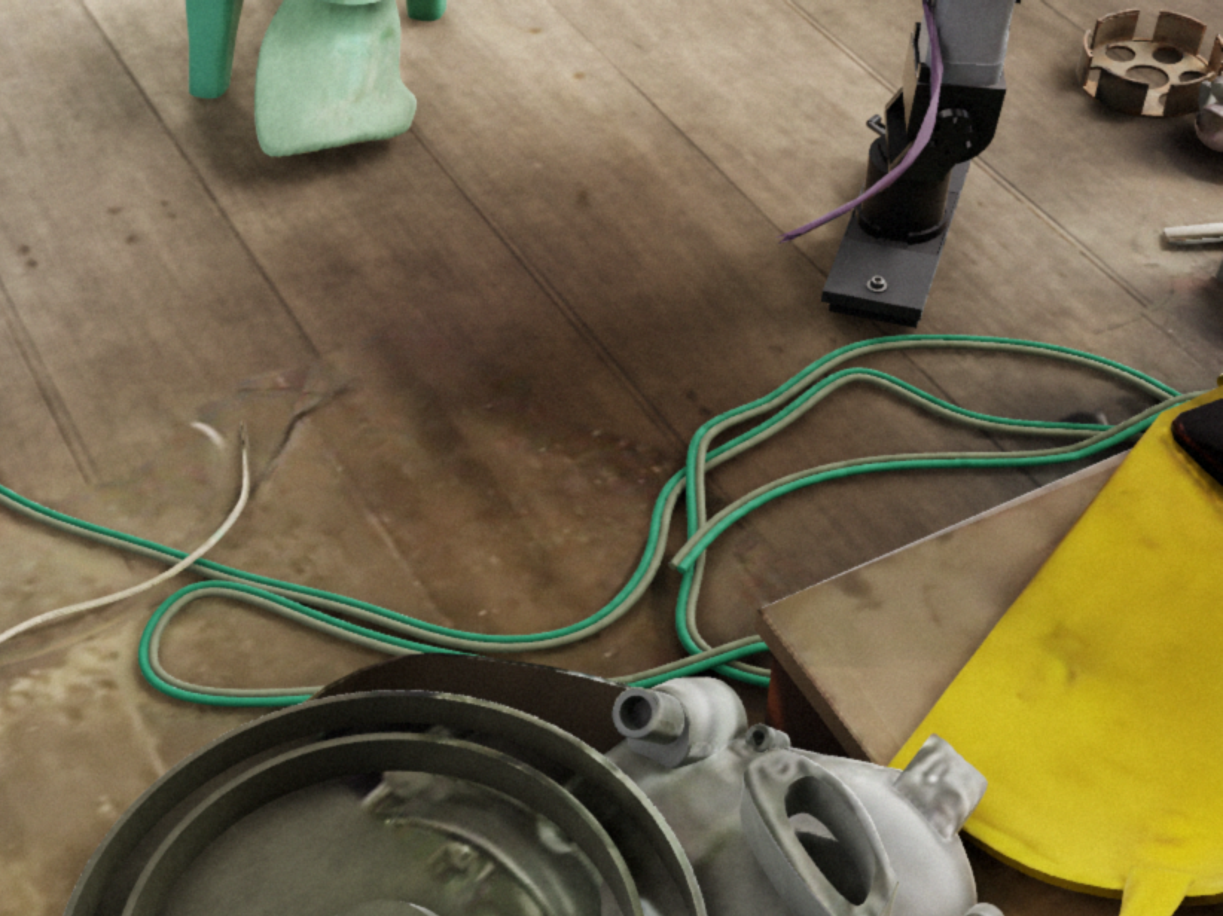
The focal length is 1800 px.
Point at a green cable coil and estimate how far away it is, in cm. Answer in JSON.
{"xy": [243, 591], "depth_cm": 120.0}
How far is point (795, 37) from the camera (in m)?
1.602
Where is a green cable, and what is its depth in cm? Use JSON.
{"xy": [725, 516], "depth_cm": 121.8}
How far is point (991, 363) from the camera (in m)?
1.312
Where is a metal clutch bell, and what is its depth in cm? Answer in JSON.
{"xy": [1179, 101], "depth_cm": 148.0}
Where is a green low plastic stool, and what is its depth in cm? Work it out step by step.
Position in the image: (335, 73)
Edges: (254, 83), (398, 60)
Apparent span = √((398 − 254)² + (83 − 60)²) = 146 px
Physical span ≈ 12.2 cm
Depth = focal length × physical span / apparent span = 1800 × 12.2 / 146 = 150.4 cm
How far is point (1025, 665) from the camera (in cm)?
93.2
